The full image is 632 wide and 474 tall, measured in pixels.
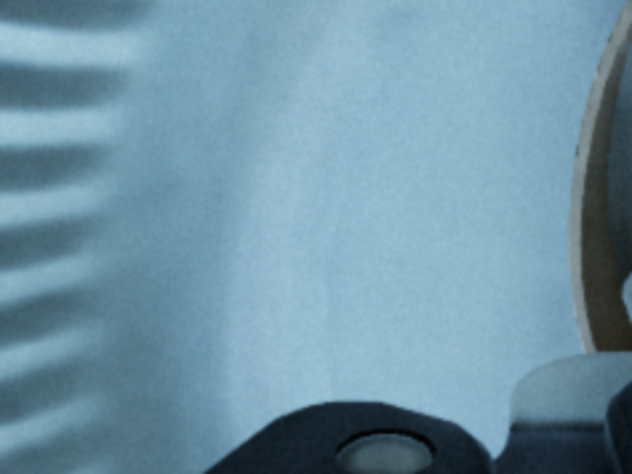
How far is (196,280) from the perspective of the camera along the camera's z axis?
20.5 centimetres

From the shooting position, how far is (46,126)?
18.6cm

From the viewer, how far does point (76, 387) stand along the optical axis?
200mm

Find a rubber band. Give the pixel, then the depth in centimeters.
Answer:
[604, 318], 19.0 centimeters

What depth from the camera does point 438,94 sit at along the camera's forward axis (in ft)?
0.63
